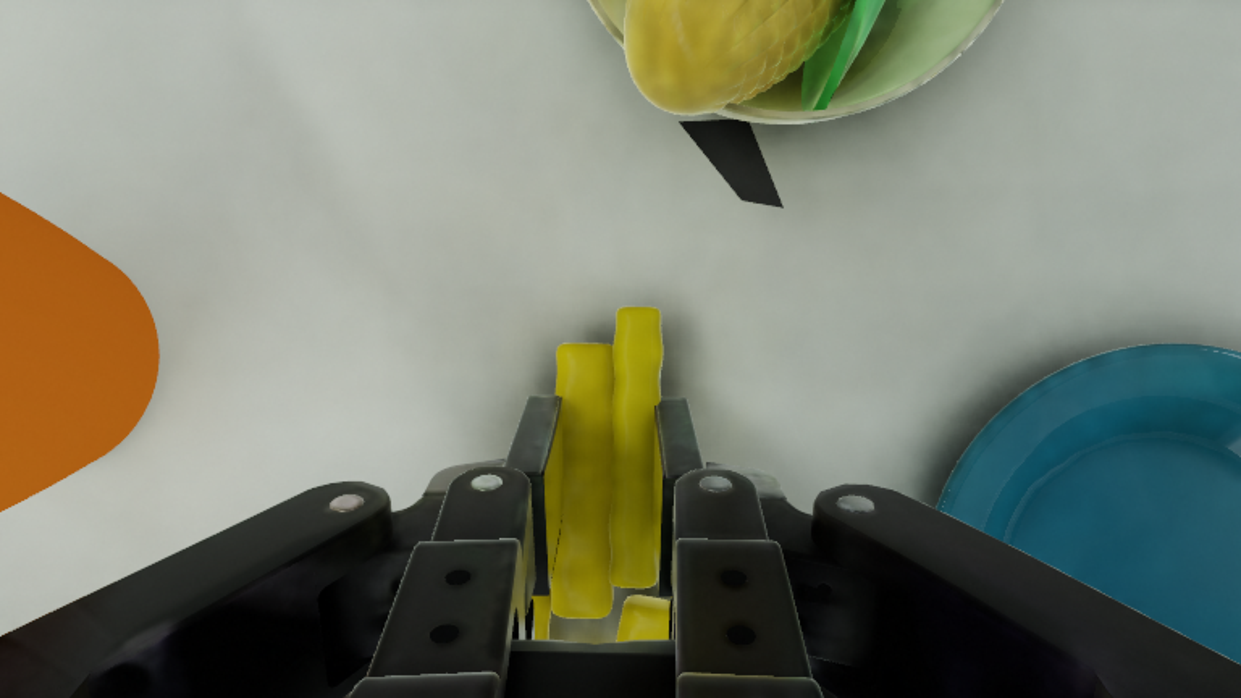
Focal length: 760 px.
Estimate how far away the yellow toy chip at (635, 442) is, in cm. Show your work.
Actual size ≈ 5.3 cm
Endpoints: (632, 587), (638, 307)
Apparent size = √((638 - 632)² + (587 - 307)²) = 280 px
Distance from the camera = focal length · actual size / apparent size = 760 · 5.3 / 280 = 14.4 cm
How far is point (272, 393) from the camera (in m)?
0.166
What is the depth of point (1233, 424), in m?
0.156
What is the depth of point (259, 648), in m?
0.086
